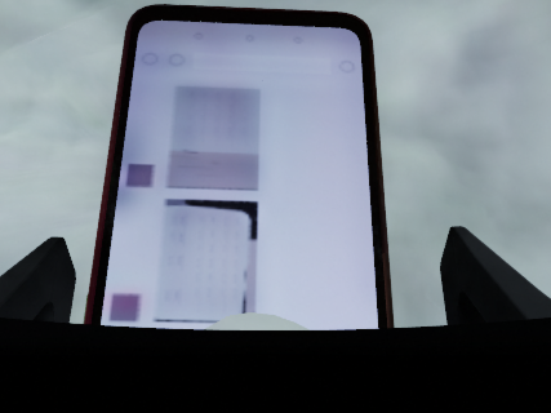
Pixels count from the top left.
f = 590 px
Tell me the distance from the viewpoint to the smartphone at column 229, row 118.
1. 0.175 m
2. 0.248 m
1. 0.175 m
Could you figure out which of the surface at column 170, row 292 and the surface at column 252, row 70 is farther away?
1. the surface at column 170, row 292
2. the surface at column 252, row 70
2. the surface at column 252, row 70
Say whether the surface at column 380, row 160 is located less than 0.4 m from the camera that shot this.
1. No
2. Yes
2. Yes
